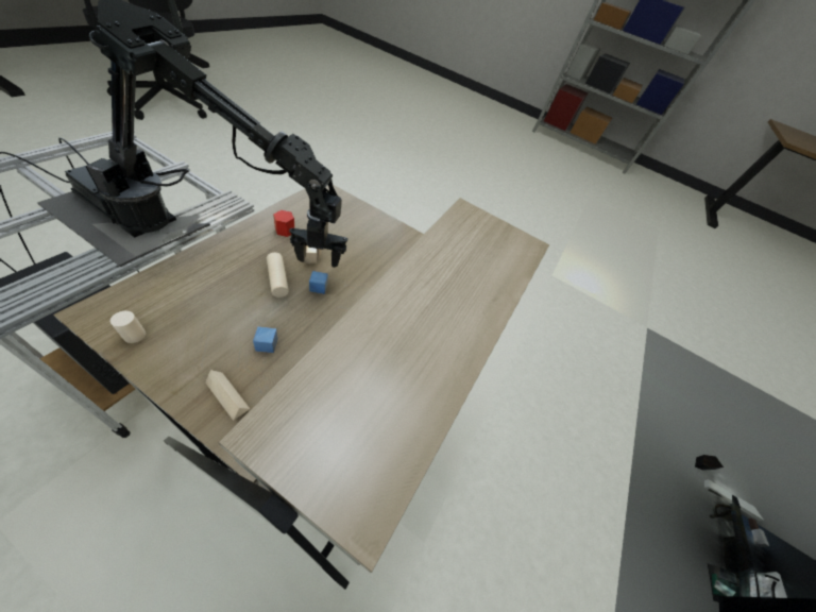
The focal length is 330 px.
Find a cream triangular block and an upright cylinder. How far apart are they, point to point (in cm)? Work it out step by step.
Cream triangular block: at (225, 395), depth ≈ 49.1 cm
Upright cylinder: at (132, 325), depth ≈ 50.7 cm
Gap across the image ≈ 18.2 cm
Depth gap = 50.7 − 49.1 = 1.6 cm
Straight-line distance = √(gap across the image² + depth gap²) = √(18.2² + 1.6²) = 18.3 cm
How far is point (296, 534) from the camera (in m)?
0.794
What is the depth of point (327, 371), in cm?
41.7
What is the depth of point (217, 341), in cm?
56.0
